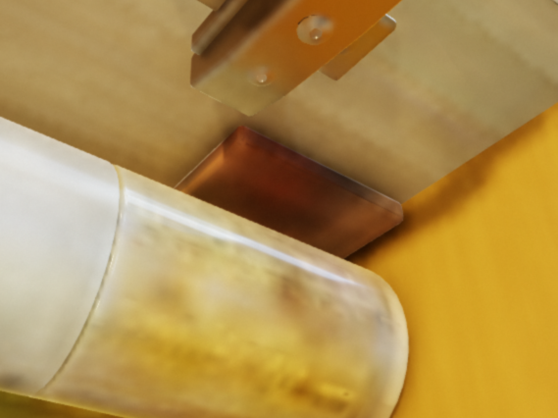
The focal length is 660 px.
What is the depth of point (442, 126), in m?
0.176
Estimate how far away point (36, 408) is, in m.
0.180
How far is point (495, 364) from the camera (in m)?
0.156
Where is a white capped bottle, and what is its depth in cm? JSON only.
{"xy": [121, 290], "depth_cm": 13.6}
